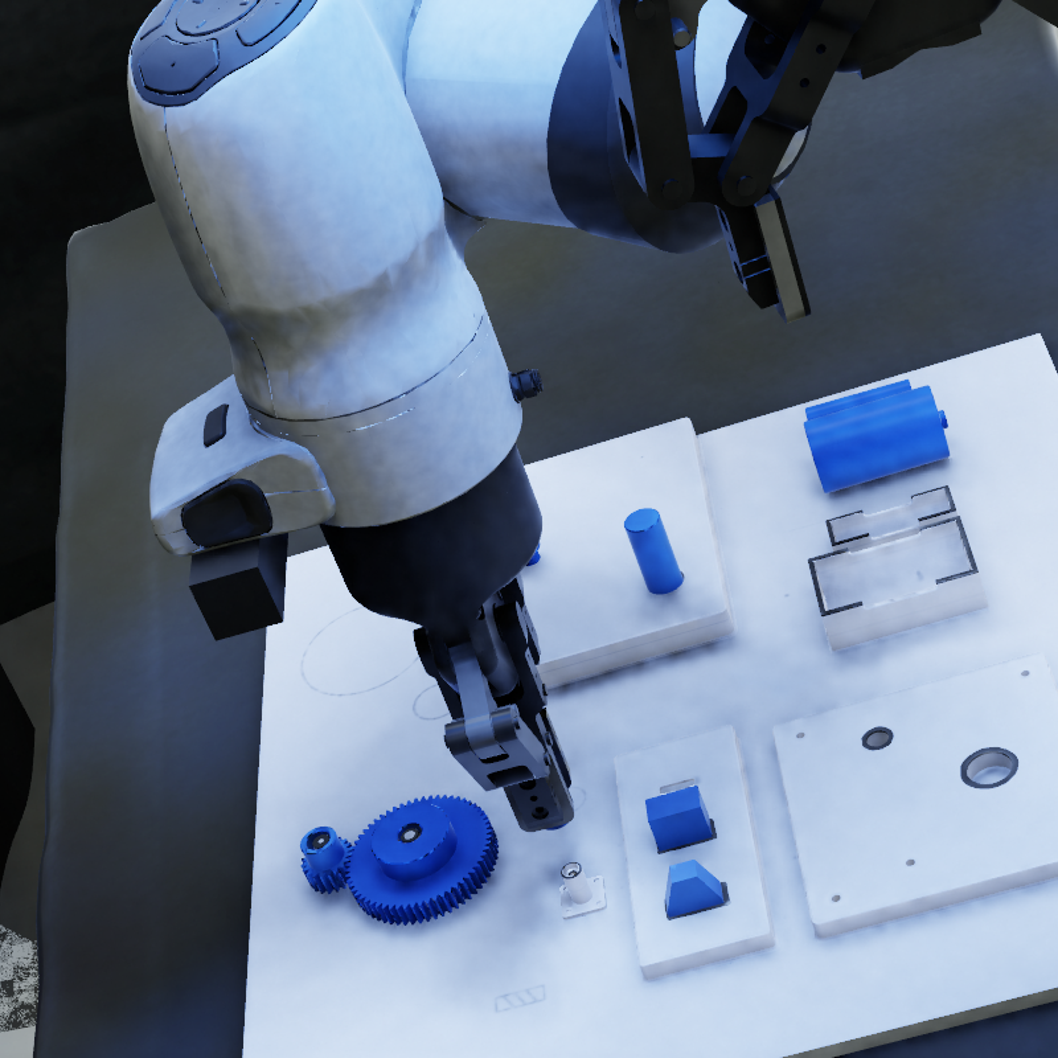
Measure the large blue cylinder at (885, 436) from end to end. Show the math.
Real size ≈ 6.2 cm
Edges: (813, 458), (946, 418)
Size in the image = √((946 − 813)² + (458 − 418)²) = 139 px
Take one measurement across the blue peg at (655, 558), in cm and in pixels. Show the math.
Real size ≈ 3.9 cm
Edges: (637, 509), (668, 592)
Size in the image = √((668 − 637)² + (592 − 509)²) = 89 px
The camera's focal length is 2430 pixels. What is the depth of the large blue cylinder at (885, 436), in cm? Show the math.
Depth = focal length × real size / size in the image = 2430 × 6.2 / 139 = 108.4 cm
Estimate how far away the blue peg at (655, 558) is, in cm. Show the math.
Depth = focal length × real size / size in the image = 2430 × 3.9 / 89 = 106.5 cm
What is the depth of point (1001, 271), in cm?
118.9
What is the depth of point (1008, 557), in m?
1.012
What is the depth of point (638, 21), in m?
0.570
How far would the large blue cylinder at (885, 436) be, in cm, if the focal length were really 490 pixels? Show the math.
Depth = focal length × real size / size in the image = 490 × 6.2 / 139 = 21.9 cm
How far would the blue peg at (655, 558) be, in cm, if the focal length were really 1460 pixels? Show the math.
Depth = focal length × real size / size in the image = 1460 × 3.9 / 89 = 64.0 cm
